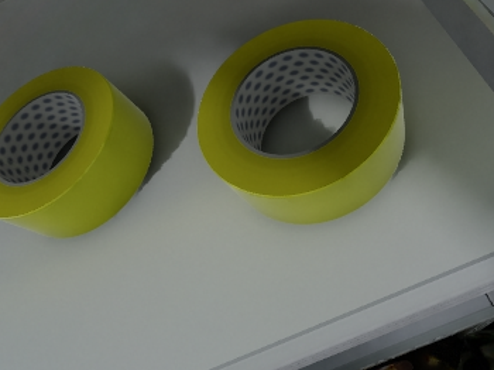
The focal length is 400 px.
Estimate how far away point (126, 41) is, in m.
0.39
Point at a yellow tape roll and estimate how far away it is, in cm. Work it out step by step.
Position in the image: (11, 199)
Endpoints: (4, 221), (119, 91)
Span in pixels = √((119 − 4)² + (221 − 91)²) = 174 px
Actual span ≈ 11.6 cm
Depth = focal length × actual span / span in pixels = 400 × 11.6 / 174 = 26.7 cm
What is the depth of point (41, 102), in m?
0.31
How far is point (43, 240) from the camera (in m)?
0.31
